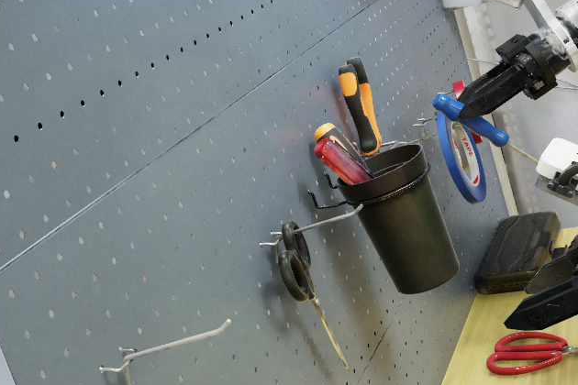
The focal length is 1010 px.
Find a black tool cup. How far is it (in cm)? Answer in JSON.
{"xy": [405, 243], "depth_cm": 91.2}
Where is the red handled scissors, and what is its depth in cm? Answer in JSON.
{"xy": [548, 351], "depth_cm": 115.3}
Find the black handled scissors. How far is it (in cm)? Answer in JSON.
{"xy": [299, 262], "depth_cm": 82.5}
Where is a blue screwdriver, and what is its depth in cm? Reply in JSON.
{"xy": [485, 131], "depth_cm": 106.0}
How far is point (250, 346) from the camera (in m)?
0.787
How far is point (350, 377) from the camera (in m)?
0.950
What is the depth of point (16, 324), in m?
0.556
